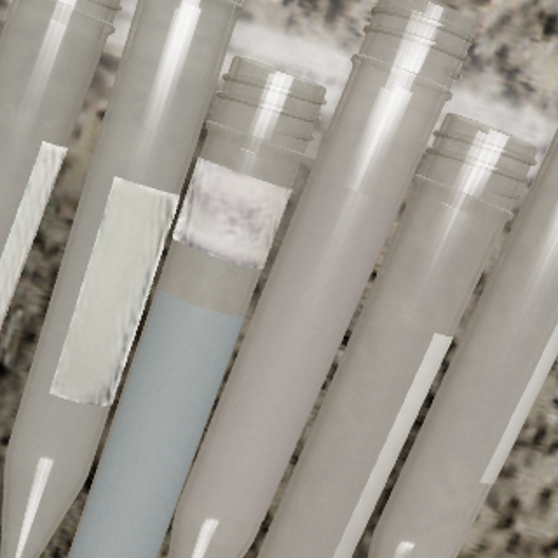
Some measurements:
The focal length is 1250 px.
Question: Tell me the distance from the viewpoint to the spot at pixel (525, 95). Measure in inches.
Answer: ~8.8 in

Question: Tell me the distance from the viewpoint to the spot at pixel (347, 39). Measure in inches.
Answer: ~8.7 in

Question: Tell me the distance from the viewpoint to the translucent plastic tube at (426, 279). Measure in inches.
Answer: ~8.3 in

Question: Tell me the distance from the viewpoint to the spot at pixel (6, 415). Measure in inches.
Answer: ~8.9 in

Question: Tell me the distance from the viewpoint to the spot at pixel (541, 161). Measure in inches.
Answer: ~8.9 in

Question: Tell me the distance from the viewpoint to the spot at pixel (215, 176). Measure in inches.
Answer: ~8.2 in

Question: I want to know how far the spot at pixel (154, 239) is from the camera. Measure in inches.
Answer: ~8.2 in

